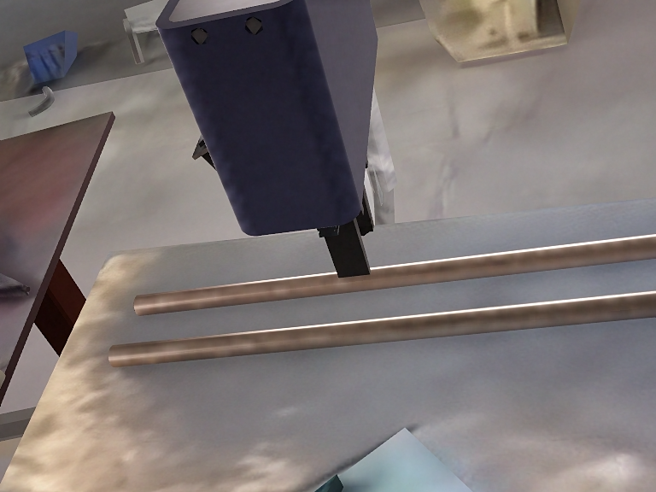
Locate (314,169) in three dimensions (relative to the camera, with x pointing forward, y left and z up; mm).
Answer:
(245, 4, 26)

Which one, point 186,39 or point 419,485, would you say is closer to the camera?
point 186,39

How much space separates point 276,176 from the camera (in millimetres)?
248

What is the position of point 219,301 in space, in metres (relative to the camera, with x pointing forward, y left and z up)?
(0.467, 0.069, -0.035)

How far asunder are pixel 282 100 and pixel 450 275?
230 millimetres

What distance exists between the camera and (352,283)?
44.6cm

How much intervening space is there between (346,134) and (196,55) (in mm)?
59

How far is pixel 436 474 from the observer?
346 millimetres

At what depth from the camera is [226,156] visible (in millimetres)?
245

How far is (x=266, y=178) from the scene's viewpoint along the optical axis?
25.0cm

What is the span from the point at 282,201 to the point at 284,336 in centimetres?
18.0

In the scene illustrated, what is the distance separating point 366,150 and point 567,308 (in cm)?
16.3

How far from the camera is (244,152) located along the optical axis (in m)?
0.243

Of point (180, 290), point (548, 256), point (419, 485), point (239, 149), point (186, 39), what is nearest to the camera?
point (186, 39)

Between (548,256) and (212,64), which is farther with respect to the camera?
(548,256)

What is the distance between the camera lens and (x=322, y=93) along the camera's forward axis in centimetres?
23.0

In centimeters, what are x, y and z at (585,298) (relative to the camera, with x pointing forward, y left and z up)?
(38.7, -13.6, -2.8)

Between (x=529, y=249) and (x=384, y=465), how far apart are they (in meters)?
0.153

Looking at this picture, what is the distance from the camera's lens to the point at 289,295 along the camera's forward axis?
1.498 ft

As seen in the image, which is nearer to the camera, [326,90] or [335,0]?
[326,90]

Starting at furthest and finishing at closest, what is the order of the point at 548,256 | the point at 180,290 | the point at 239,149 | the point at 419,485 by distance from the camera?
the point at 180,290, the point at 548,256, the point at 419,485, the point at 239,149

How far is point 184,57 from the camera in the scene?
0.728 feet

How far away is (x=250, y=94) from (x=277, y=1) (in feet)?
0.099
